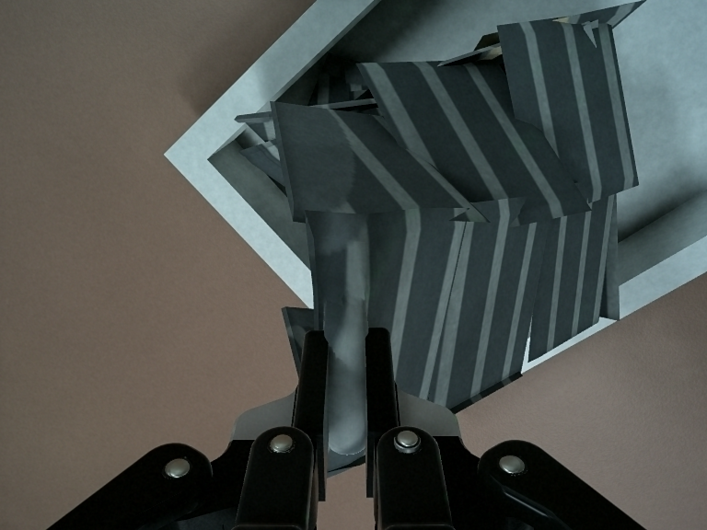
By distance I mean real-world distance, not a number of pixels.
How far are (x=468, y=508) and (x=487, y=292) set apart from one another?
0.457ft

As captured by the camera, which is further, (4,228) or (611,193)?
(4,228)

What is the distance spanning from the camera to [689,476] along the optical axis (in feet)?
1.728

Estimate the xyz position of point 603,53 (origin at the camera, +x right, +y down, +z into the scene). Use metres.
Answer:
(0.123, -0.104, 0.301)

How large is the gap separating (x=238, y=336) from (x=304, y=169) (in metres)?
0.371

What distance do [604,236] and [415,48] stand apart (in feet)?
0.595

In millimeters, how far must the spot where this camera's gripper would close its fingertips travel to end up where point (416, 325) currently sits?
48

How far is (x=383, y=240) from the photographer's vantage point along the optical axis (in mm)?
170

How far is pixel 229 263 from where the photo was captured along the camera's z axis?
1.688ft

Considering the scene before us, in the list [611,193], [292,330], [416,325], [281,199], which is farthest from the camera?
[281,199]

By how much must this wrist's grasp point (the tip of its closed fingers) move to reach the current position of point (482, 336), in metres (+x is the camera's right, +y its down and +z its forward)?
(0.054, 0.004, 0.087)

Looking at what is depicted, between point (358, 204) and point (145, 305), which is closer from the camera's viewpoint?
point (358, 204)

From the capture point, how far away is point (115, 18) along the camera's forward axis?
17.39 inches

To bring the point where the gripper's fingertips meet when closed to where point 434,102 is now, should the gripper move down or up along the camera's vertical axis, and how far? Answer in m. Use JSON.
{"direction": "up", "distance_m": 0.094}

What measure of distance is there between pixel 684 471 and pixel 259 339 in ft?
1.261

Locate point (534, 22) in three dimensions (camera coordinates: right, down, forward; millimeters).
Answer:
(82, -111, 279)

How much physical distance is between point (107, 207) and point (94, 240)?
3.6 cm

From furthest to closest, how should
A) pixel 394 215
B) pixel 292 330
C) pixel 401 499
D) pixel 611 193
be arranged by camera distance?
1. pixel 611 193
2. pixel 292 330
3. pixel 394 215
4. pixel 401 499

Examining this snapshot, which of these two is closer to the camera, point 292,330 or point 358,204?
point 358,204

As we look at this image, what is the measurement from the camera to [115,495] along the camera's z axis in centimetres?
10.5

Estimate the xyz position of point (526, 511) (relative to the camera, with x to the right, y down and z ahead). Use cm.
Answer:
(2.9, 4.1, 10.3)

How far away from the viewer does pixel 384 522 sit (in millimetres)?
101

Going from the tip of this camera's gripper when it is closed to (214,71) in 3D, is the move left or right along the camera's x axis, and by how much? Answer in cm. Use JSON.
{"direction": "left", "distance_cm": 9.9}

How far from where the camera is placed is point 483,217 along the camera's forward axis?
21.0 centimetres

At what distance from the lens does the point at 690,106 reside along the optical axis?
15.61 inches

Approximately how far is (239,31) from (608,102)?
256 mm

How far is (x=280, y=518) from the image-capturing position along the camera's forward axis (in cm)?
10.1
